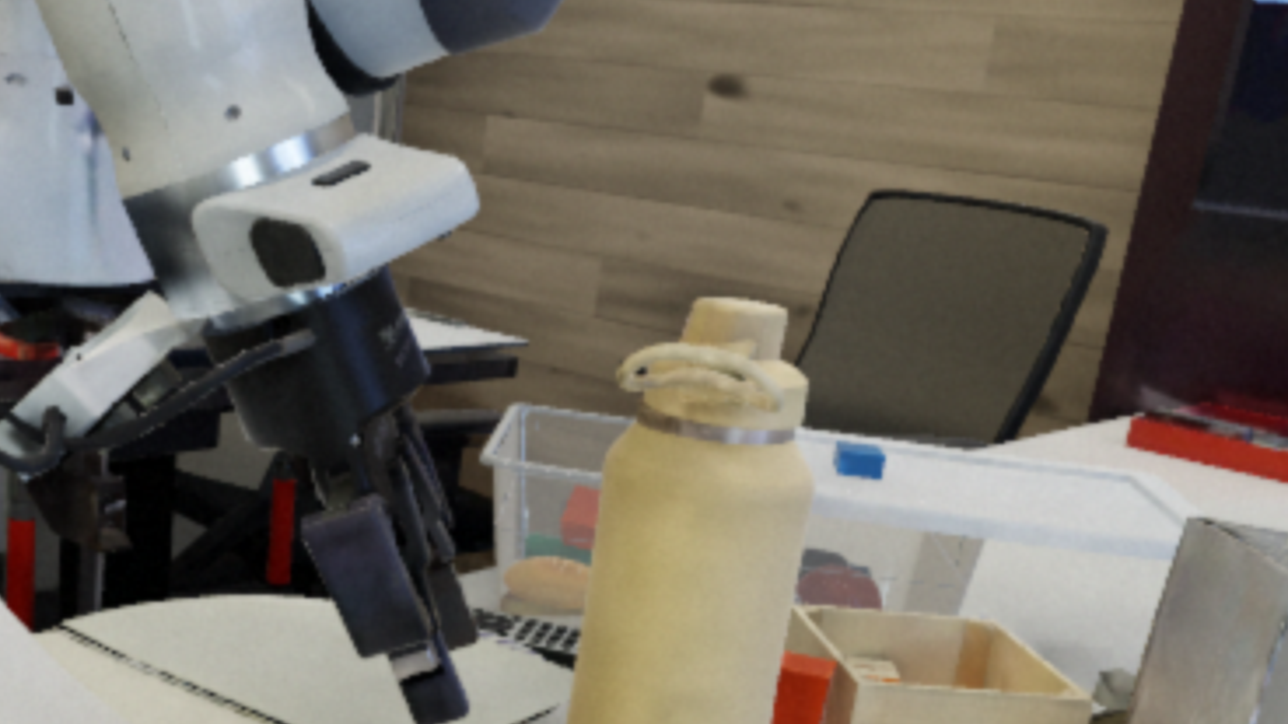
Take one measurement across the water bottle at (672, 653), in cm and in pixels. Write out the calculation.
True size ≈ 8.8 cm
Edges: (581, 637), (780, 673)
Apparent size = √((780 − 581)² + (673 − 637)²) = 202 px
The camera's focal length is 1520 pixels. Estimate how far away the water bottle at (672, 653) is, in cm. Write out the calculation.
Depth = focal length × true size ÷ apparent size = 1520 × 8.8 ÷ 202 = 66.2 cm
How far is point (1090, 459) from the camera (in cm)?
181.7
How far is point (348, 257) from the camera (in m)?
0.479
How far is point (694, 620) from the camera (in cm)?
63.5
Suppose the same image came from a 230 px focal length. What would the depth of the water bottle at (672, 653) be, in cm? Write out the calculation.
Depth = focal length × true size ÷ apparent size = 230 × 8.8 ÷ 202 = 10.0 cm
